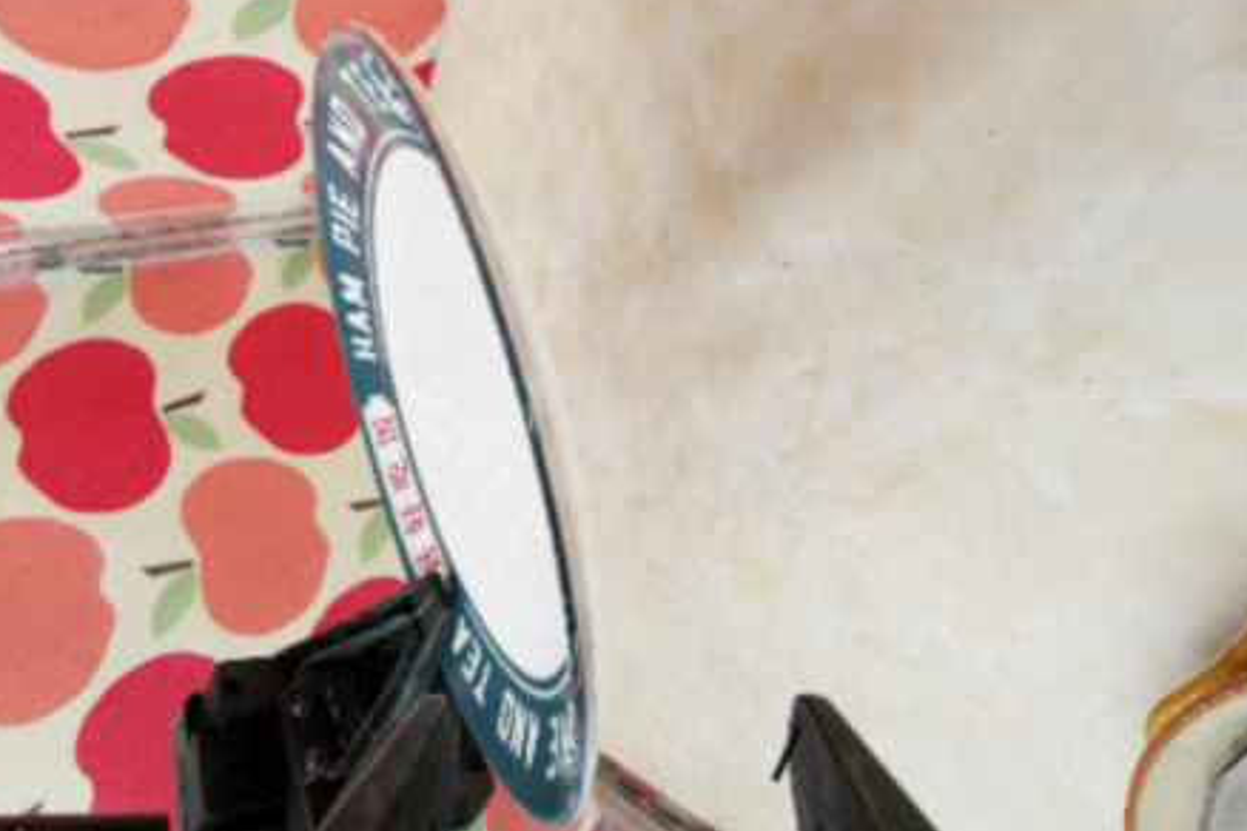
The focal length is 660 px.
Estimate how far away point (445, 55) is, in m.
0.600
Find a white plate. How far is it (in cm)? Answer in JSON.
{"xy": [417, 209], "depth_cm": 15.6}
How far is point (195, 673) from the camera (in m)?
0.646
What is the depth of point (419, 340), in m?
0.188
